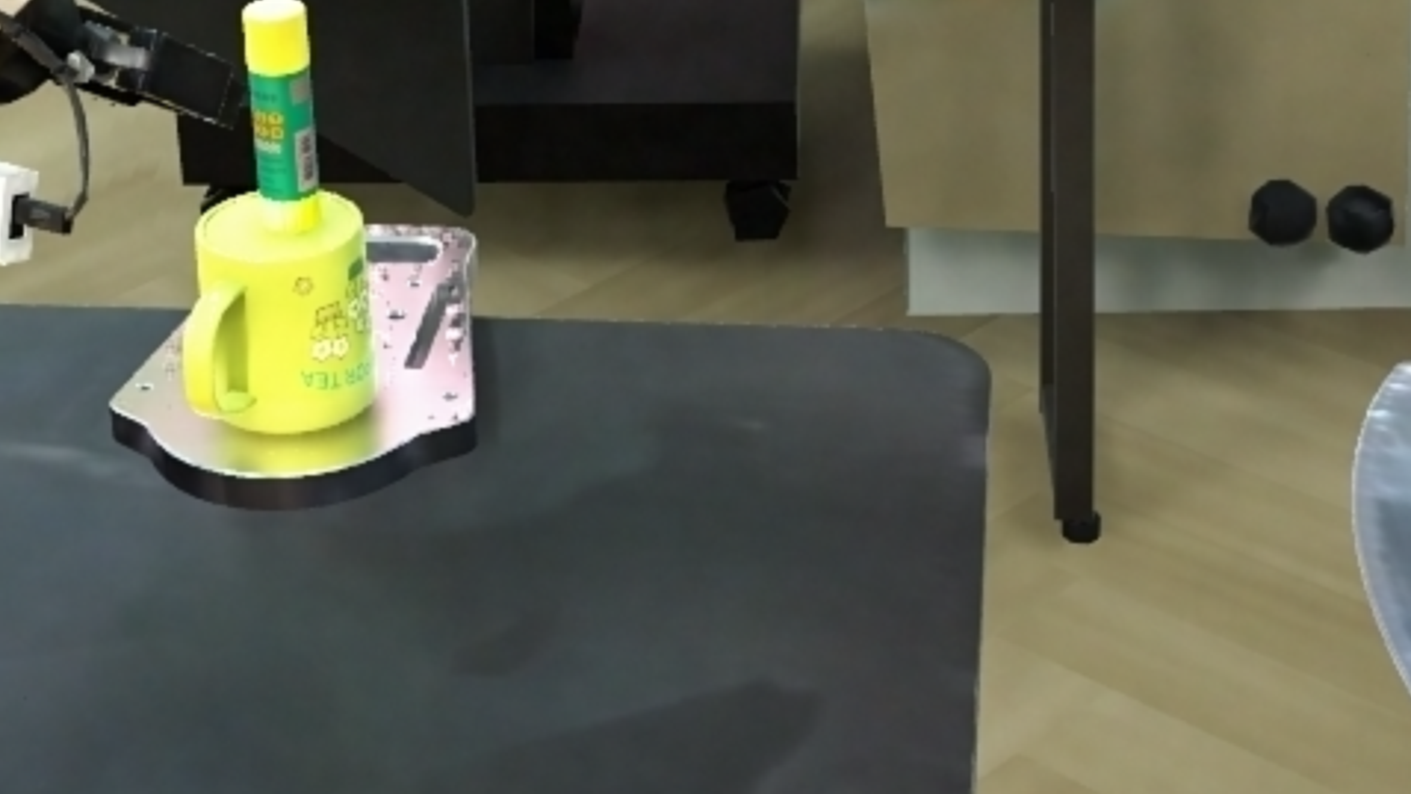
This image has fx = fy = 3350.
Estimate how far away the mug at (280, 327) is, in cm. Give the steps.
Real size ≈ 10.0 cm
Edges: (280, 233), (280, 433)
Size in the image = 433 - 233 = 200 px
Depth = focal length * real size / size in the image = 3350 * 10.0 / 200 = 167.5 cm
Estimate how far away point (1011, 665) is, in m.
2.77
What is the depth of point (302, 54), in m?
1.63
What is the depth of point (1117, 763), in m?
2.63
